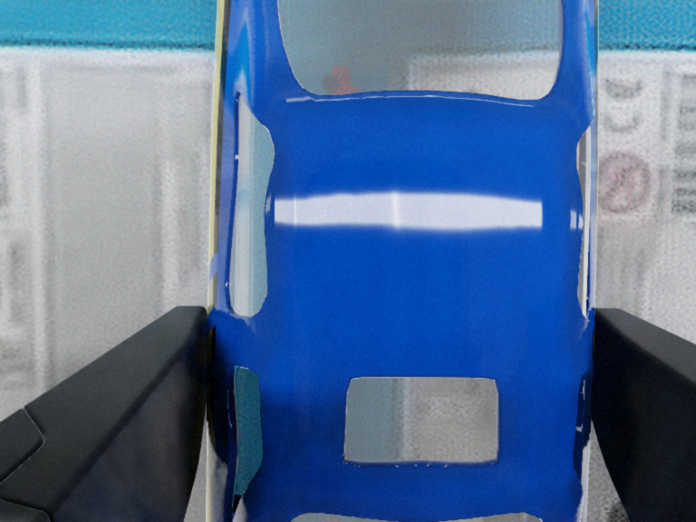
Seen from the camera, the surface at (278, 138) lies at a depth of 8 cm.
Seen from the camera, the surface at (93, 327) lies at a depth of 15 cm.
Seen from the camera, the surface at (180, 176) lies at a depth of 14 cm.
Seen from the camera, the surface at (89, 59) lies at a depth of 14 cm.
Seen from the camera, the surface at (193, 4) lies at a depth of 14 cm.
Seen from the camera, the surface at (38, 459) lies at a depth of 7 cm.
